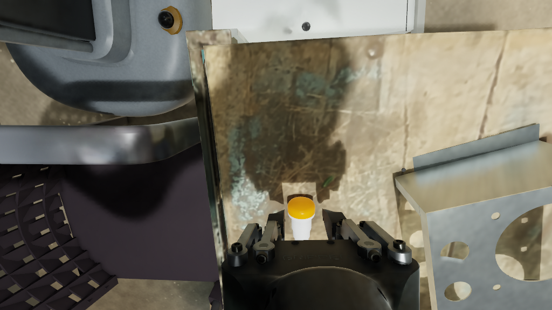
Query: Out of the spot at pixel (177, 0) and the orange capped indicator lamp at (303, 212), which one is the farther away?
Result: spot at pixel (177, 0)
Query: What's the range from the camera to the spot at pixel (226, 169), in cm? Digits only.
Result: 23.7
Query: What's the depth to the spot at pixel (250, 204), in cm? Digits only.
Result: 24.8
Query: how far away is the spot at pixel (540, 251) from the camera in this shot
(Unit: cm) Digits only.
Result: 25.0
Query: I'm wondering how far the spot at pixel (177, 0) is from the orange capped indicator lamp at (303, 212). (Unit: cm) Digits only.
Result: 65.1
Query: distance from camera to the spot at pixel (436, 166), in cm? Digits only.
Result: 22.5
